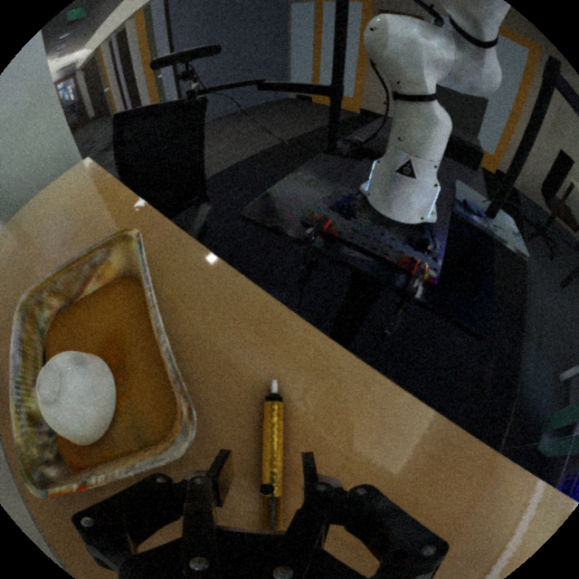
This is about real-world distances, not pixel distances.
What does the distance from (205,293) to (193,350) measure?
0.268 feet

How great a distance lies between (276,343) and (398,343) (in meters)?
1.022

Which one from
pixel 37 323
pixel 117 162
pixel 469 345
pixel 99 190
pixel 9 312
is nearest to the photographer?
pixel 37 323

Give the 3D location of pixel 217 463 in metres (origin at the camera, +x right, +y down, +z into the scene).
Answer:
(-0.041, 0.100, 0.114)

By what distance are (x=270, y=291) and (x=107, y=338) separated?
1.028 meters

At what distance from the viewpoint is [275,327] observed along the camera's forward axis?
0.295m

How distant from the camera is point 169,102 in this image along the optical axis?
0.541m

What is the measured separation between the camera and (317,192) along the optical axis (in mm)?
582

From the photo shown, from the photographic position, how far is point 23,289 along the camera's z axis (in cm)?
32.1

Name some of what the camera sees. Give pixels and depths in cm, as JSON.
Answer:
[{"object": "foil tray", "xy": [122, 307], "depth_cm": 30.0}, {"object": "yellow cylinder", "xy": [273, 473], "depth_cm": 18.7}, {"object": "white bowl", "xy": [78, 412], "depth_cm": 17.3}]

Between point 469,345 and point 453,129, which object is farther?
point 469,345

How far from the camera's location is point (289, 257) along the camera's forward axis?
1.422 meters

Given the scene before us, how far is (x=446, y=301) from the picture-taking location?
396 millimetres

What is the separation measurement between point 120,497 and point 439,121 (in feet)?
1.738

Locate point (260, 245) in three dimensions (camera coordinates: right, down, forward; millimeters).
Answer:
(-177, -265, 1475)

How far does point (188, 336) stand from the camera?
0.938 ft

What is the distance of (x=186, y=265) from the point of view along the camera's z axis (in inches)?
13.75

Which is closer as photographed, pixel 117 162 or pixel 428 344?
pixel 117 162
